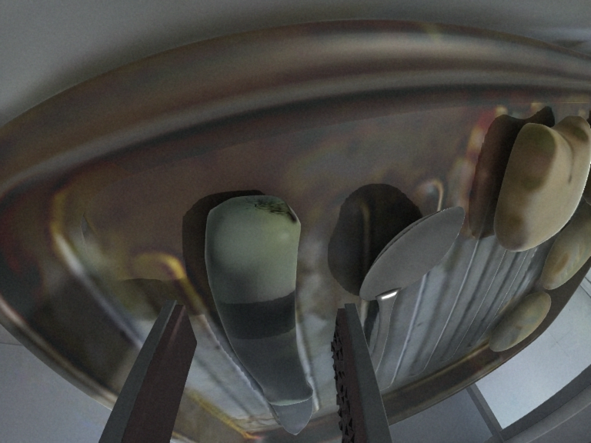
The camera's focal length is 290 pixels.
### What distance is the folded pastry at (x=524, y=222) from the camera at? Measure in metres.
The folded pastry at (x=524, y=222) sits about 0.101 m away.

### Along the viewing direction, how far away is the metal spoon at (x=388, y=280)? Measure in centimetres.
It's about 12.8 cm away.

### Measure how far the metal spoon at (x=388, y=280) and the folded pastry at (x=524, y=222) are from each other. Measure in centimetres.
I get 6.9 cm.

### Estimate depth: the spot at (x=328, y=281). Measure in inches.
Approximately 4.7 in.

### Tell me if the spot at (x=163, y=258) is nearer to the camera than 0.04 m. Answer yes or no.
no

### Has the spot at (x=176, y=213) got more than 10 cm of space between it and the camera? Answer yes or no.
no

